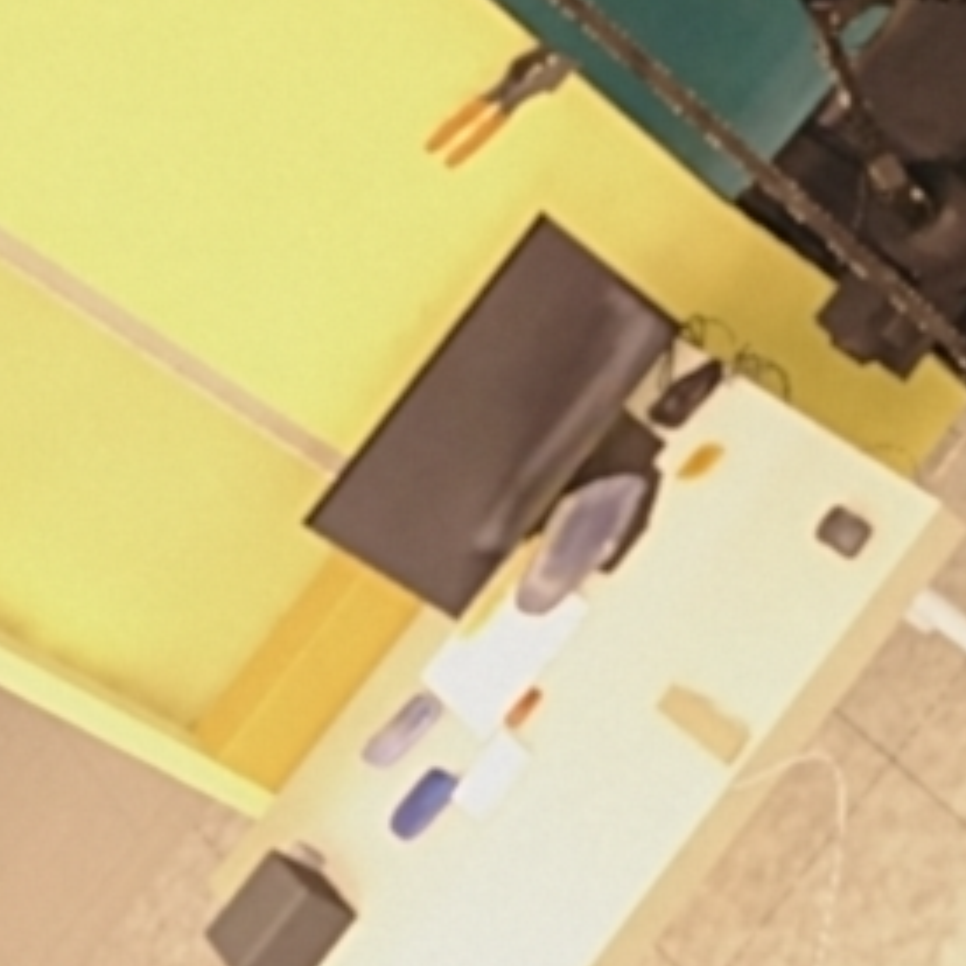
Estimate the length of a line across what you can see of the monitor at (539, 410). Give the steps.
True span ≈ 49.8 cm
Endpoints: (402, 589), (636, 285)
Span in the image = √((636 - 402)² + (589 - 285)²) = 384 px
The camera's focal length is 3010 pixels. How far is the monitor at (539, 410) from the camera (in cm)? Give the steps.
Depth = focal length × true span / span in the image = 3010 × 49.8 / 384 = 390.4 cm
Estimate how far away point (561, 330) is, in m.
3.87
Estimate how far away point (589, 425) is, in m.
3.97
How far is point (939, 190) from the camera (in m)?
3.72
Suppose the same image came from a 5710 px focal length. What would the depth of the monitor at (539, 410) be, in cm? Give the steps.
Depth = focal length × true span / span in the image = 5710 × 49.8 / 384 = 740.5 cm
